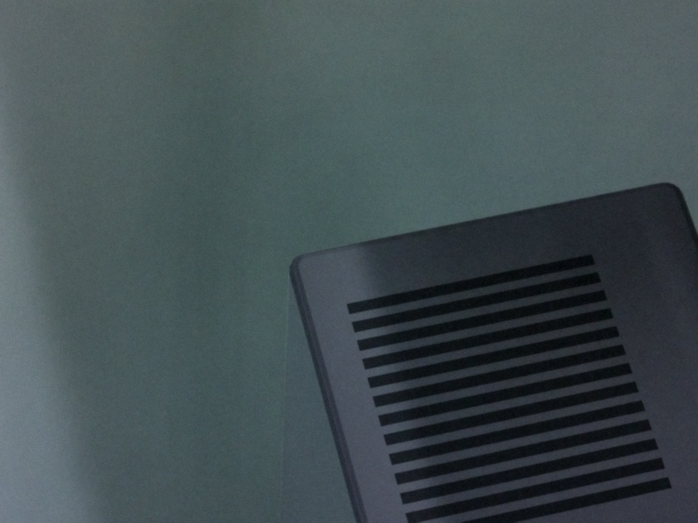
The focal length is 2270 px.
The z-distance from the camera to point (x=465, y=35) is 1.5 meters.
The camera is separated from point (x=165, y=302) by 1.4 meters.
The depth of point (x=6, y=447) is 1.4 meters.
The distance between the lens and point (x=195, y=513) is 1.4 meters.
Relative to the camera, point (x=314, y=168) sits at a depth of 1.5 meters.
